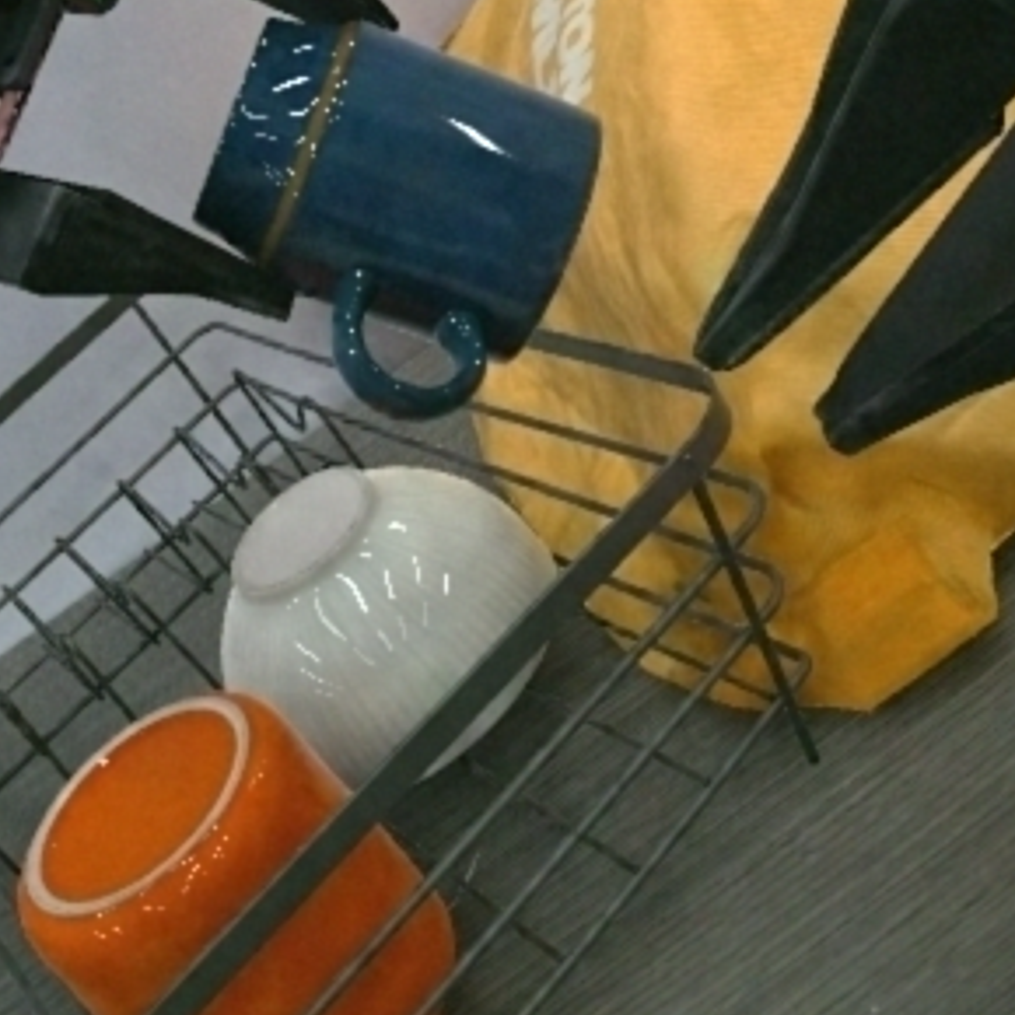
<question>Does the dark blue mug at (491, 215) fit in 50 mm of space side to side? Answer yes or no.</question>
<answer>no</answer>
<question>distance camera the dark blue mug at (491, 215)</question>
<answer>370 mm</answer>
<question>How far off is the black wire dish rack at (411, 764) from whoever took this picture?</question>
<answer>390 mm</answer>
